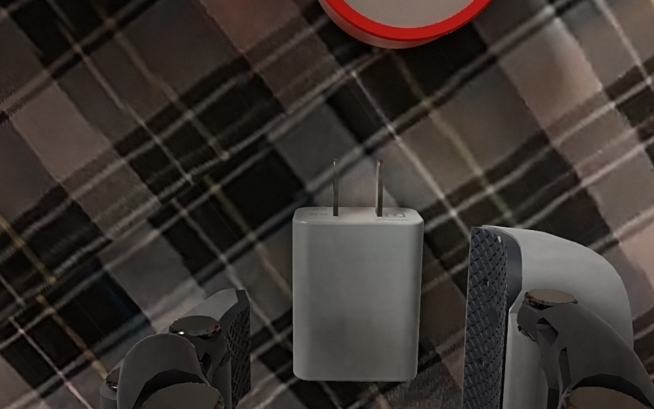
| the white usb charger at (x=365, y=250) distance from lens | 14 cm. |
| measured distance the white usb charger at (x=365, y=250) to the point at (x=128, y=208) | 8 cm. |
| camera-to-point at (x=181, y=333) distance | 8 cm. |
